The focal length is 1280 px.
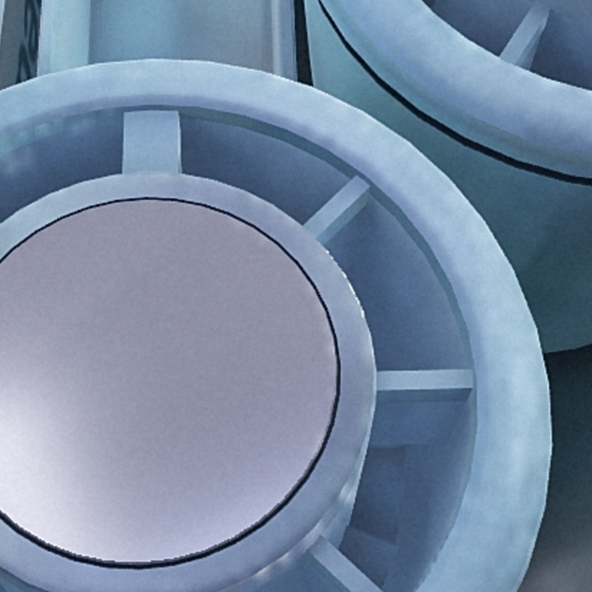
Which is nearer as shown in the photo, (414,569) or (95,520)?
(95,520)

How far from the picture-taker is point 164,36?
157 mm

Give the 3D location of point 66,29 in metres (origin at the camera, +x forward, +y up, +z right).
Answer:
(0.136, 0.028, -0.025)

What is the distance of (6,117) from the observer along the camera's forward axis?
102 mm

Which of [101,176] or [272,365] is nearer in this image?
[272,365]

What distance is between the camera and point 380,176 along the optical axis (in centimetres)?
10.0

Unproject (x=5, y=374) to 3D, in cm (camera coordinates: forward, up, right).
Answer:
(9.0, -0.5, -2.0)

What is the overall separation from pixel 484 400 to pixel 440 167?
0.097 feet

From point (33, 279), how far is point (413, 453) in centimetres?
4.5

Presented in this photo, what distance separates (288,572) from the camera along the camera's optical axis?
0.09 metres

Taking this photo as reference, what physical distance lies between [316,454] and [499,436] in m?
0.01

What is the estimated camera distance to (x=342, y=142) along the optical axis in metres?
0.10

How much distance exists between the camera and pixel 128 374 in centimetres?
9.0

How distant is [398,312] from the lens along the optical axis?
0.365 feet

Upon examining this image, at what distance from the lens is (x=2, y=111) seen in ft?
0.34

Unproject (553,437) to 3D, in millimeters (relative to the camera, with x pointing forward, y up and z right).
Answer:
(154, -17, 30)

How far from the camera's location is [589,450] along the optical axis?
153 mm

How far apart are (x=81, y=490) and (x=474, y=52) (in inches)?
1.90

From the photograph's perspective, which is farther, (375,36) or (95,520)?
(375,36)
